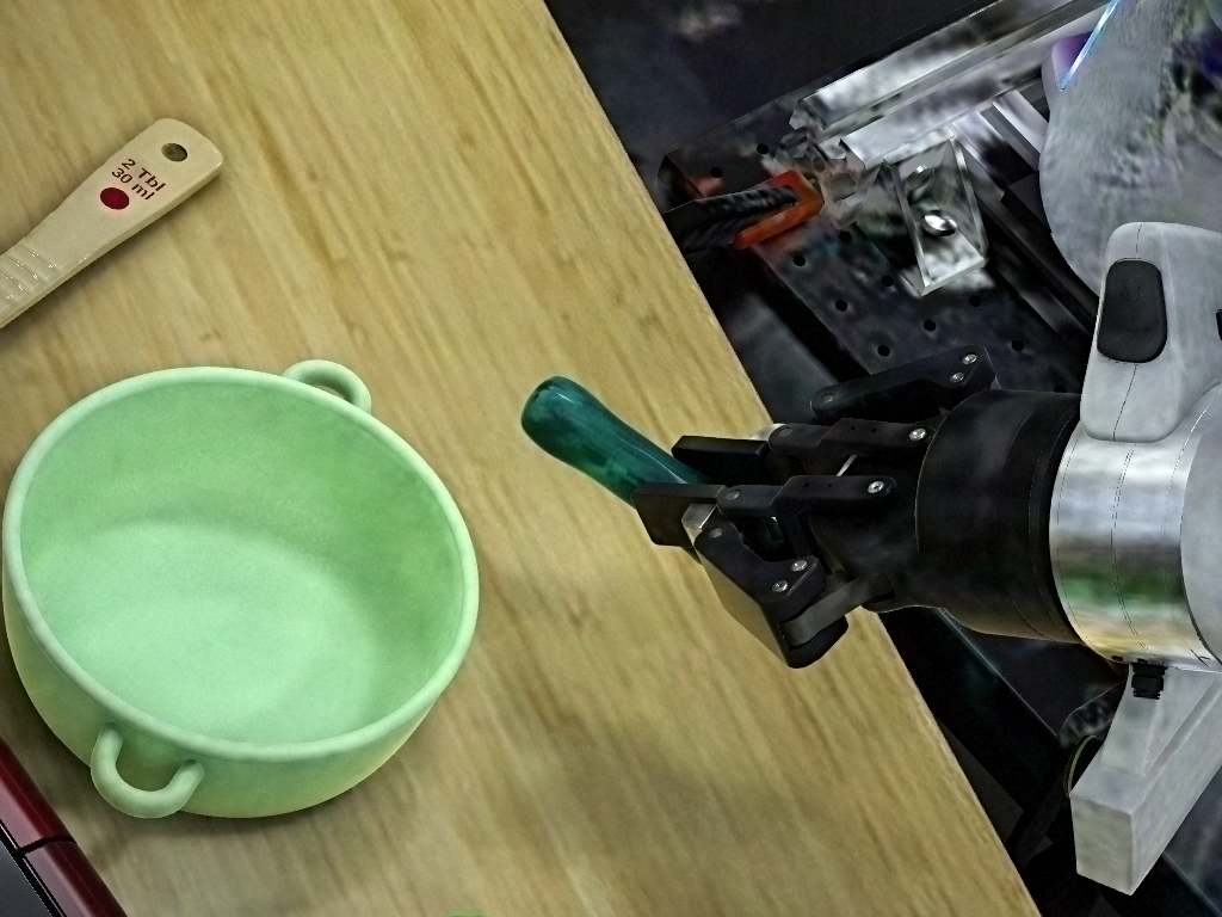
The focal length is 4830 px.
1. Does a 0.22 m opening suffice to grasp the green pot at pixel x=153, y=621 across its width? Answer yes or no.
Yes
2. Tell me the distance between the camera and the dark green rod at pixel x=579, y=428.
1.56 m
